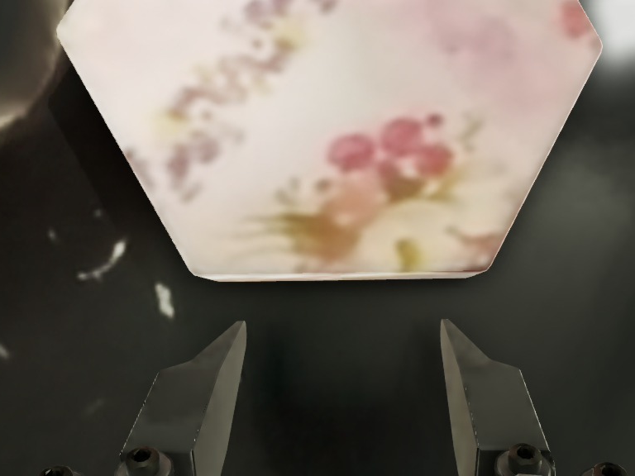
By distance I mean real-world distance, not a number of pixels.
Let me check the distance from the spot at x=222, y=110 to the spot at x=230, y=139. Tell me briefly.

Somewhere around 0.3 inches.

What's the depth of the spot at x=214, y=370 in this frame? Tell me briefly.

5.8 inches from the camera.

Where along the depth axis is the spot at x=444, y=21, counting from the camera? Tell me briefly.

About 7.7 inches from the camera.

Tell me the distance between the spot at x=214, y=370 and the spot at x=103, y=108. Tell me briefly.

Just about 3.5 inches.

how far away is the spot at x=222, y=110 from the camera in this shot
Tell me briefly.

Roughly 7.7 inches from the viewpoint.

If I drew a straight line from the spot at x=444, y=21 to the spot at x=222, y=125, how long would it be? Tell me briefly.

Approximately 2.7 inches.

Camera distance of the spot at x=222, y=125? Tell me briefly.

7.7 inches from the camera.

